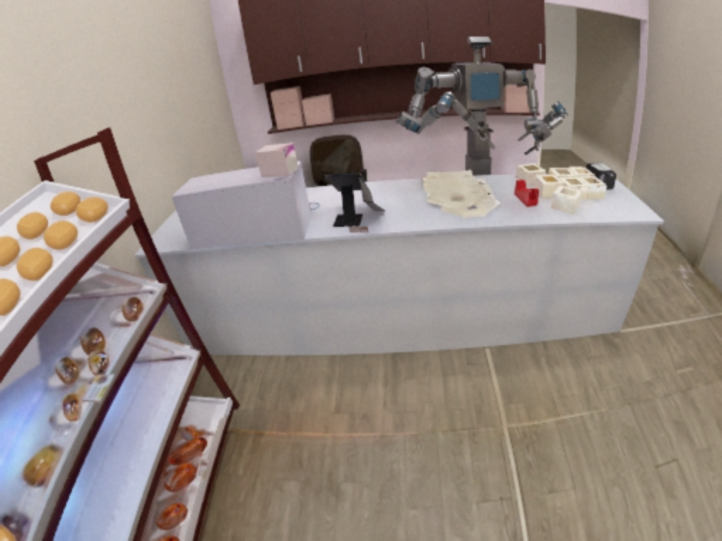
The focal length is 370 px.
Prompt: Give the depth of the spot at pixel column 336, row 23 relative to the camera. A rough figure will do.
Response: 249 cm

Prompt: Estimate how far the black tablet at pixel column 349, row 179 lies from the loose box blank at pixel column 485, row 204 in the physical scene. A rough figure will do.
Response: 71 cm

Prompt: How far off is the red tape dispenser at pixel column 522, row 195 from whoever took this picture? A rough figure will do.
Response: 181 cm

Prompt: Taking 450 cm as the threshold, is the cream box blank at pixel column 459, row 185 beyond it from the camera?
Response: no

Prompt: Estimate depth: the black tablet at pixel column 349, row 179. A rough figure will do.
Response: 174 cm

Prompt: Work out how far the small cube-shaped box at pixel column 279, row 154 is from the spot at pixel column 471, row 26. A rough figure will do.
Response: 209 cm

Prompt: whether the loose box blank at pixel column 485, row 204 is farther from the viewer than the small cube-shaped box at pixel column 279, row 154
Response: yes

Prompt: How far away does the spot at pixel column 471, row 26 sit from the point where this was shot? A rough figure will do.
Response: 243 cm

